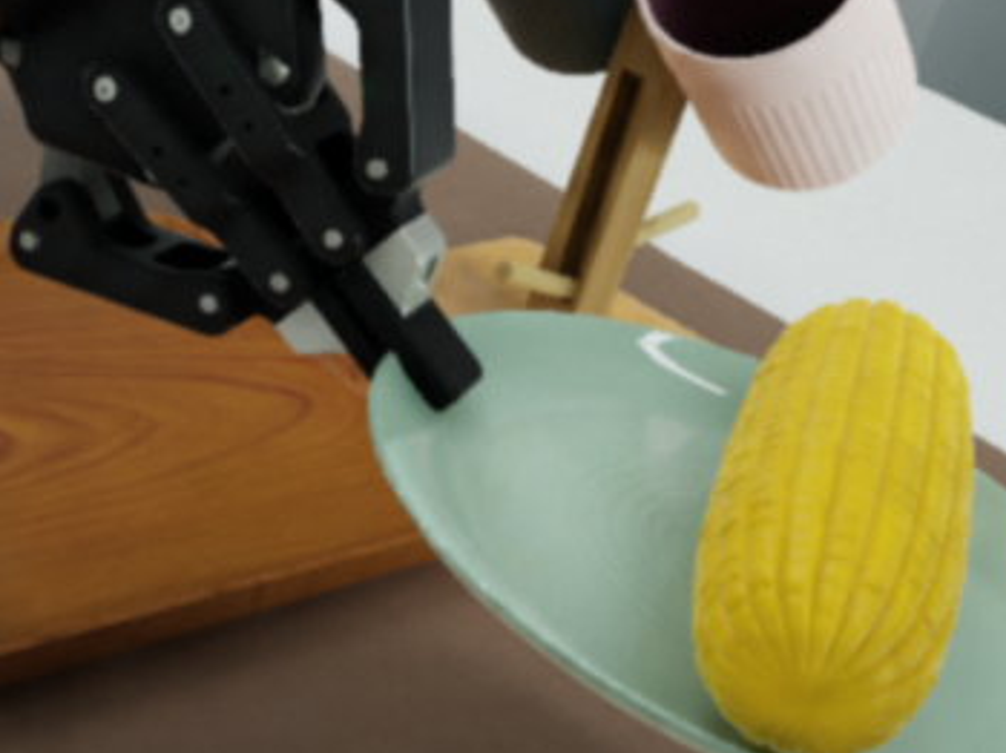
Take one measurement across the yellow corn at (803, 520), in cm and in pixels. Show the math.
Real size: about 4.8 cm
Endpoints: (710, 500), (965, 555)
Apparent size = sqrt((965 - 710)^2 + (555 - 500)^2) = 261 px
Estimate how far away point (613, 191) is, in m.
0.683
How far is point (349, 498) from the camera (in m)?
0.564
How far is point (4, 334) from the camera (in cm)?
59.3
